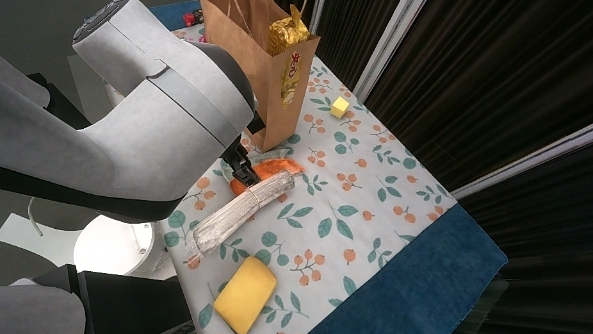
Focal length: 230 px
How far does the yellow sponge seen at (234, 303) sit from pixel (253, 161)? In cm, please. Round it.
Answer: 27 centimeters
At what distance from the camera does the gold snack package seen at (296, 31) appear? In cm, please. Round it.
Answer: 35 centimeters
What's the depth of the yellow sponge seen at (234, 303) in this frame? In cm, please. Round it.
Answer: 37 centimeters
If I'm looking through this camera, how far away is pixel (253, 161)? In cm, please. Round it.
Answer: 50 centimeters
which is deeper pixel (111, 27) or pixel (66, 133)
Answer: Pixel (111, 27)
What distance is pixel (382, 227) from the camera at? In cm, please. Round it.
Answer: 51 centimeters
